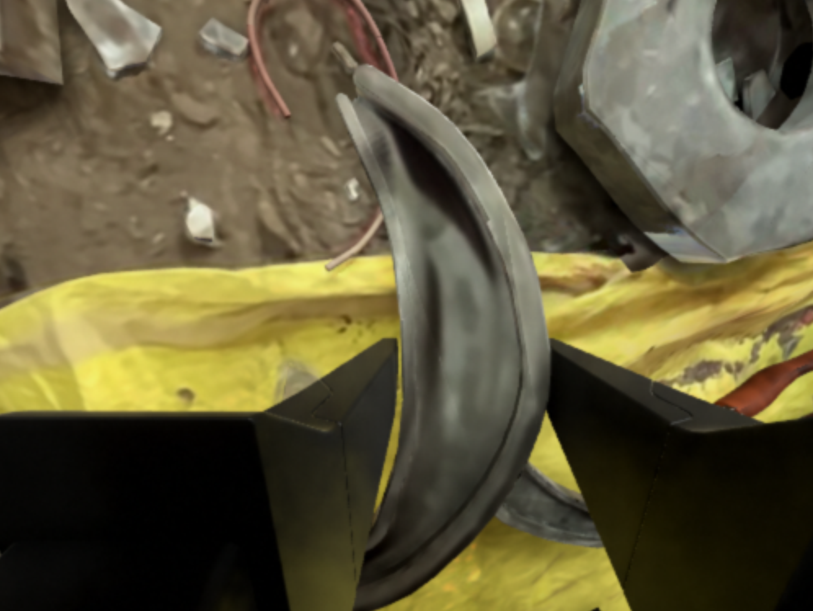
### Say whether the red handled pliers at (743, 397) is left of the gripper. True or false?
False.

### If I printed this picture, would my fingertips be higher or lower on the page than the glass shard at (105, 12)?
Lower.

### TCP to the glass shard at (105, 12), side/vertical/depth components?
5.2 inches to the left, 4.2 inches up, 3.1 inches forward.

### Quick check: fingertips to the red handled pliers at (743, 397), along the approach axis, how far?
3.6 inches.

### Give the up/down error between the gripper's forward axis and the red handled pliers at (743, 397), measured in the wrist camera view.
3.0 inches down.

